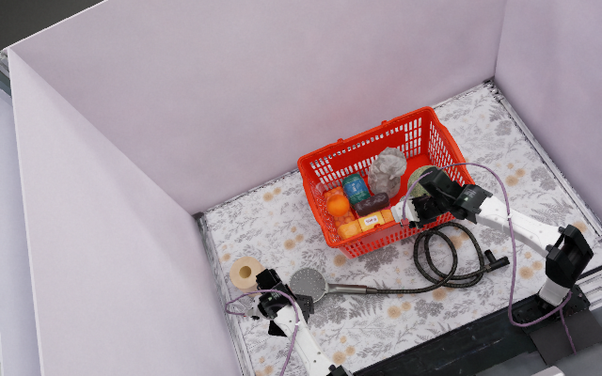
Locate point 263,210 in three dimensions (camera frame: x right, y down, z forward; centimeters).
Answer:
(-13.2, 7.8, 183.8)

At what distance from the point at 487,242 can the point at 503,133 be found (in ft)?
1.291

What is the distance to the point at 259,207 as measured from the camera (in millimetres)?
1847

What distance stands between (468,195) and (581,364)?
621 mm

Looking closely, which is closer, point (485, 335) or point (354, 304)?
point (485, 335)

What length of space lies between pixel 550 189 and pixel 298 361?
3.133 ft

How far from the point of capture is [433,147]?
1.670 metres

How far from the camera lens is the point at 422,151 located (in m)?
1.765

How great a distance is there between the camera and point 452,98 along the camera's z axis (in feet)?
6.142

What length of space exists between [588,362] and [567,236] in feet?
1.641

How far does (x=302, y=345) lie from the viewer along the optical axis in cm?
113.6

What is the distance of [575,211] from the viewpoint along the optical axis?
1.589 metres

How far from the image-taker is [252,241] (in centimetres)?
179.6

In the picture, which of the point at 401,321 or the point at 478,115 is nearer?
the point at 401,321

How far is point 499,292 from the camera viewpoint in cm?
153.8

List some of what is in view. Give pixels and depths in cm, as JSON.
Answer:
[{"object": "dark grey shower hose", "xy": [449, 276], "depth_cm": 153.5}, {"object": "red shopping basket", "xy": [368, 242], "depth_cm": 156.4}, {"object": "black angle valve", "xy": [501, 260], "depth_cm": 153.9}]

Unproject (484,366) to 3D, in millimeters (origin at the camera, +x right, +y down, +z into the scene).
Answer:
(519, 503, 1463)

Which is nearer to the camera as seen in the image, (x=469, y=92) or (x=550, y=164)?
(x=550, y=164)
